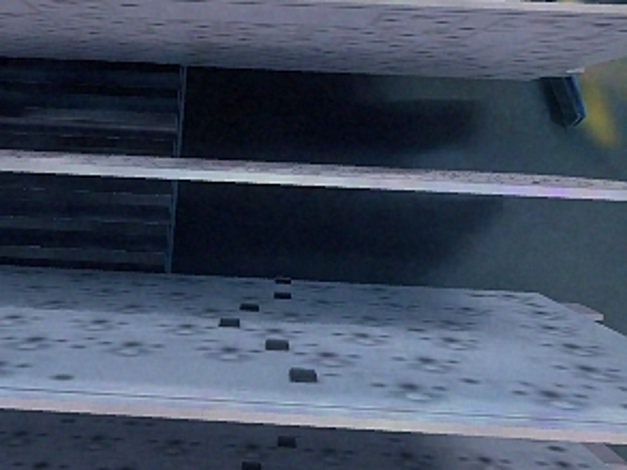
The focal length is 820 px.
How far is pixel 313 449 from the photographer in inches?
8.13

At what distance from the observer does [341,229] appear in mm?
274

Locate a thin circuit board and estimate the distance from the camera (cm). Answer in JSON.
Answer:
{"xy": [604, 191], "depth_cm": 14.0}

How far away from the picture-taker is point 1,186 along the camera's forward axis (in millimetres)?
251

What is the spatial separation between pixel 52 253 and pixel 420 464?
4.66 inches

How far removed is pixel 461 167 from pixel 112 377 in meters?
0.178

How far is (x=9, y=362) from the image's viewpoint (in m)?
0.139

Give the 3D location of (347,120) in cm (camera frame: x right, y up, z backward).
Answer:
(1.2, 4.0, -28.7)

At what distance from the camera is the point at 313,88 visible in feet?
0.949

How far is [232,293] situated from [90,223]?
54 mm

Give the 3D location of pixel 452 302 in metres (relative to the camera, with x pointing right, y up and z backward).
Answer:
(0.037, -0.018, -0.230)

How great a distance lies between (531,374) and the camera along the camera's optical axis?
15.8 cm

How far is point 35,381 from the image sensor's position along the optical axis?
5.10 inches

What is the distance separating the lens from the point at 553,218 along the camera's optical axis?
283 mm
